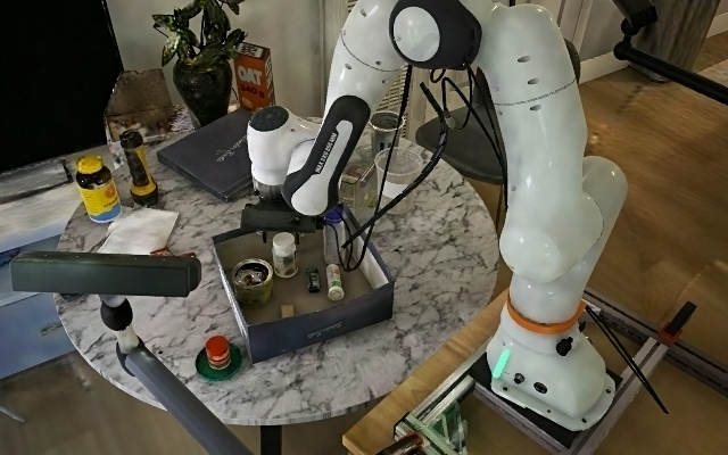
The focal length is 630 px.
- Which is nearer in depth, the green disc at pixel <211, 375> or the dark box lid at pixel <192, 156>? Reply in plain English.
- The green disc at pixel <211, 375> and the dark box lid at pixel <192, 156> differ in depth, and the closer of them is the green disc.
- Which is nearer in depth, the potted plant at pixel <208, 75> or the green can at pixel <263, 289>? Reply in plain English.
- The potted plant at pixel <208, 75> and the green can at pixel <263, 289> differ in depth, and the closer of them is the green can.
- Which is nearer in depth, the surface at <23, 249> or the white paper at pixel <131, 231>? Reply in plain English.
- The surface at <23, 249> and the white paper at pixel <131, 231> differ in depth, and the closer of them is the white paper at pixel <131, 231>.
